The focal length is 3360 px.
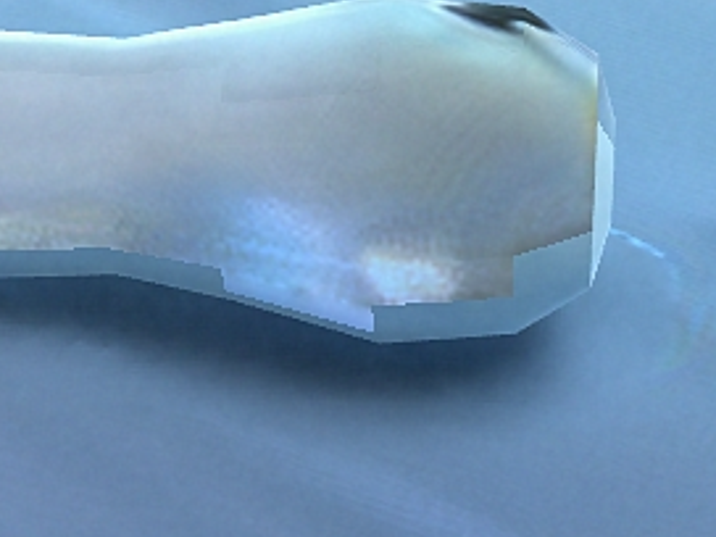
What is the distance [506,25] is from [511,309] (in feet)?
0.138

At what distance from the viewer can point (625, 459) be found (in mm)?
502

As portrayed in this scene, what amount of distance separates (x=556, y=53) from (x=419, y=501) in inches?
2.74

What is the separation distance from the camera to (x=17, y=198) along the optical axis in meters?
0.503

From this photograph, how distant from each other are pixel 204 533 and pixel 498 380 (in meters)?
0.062

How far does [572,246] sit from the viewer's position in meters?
0.497

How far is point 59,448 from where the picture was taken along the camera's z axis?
1.613 ft

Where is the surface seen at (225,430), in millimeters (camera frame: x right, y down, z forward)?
(-20, 24, 497)

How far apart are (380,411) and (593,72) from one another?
2.37 inches

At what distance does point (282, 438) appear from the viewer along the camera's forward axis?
49.9cm

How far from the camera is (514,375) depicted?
518mm

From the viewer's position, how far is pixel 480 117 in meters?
0.489

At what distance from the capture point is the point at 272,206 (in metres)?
0.494

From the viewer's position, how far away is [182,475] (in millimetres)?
486

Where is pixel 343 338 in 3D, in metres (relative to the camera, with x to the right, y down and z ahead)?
(-0.002, 0.011, 0.523)

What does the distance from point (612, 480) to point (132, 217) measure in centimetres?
8.1

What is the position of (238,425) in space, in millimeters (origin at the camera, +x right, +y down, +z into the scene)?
(-18, 23, 500)
